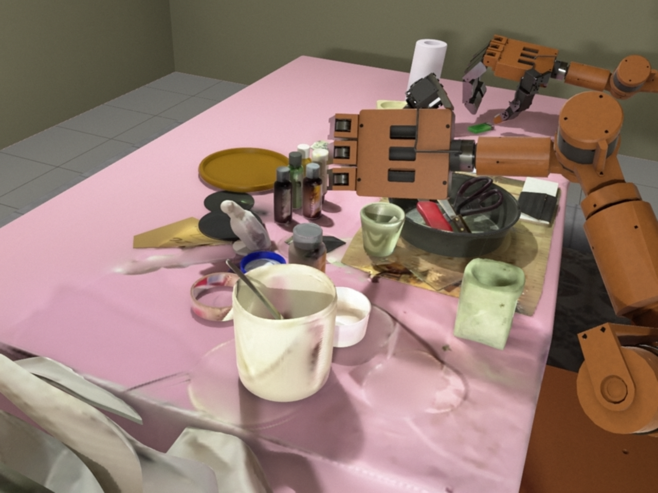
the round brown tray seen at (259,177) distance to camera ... 1279 mm
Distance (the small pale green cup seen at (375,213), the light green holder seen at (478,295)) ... 287 mm
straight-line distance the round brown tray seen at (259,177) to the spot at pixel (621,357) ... 873 mm
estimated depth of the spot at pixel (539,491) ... 1134 mm
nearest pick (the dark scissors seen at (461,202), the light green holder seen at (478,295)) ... the light green holder
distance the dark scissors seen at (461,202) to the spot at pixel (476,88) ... 584 mm
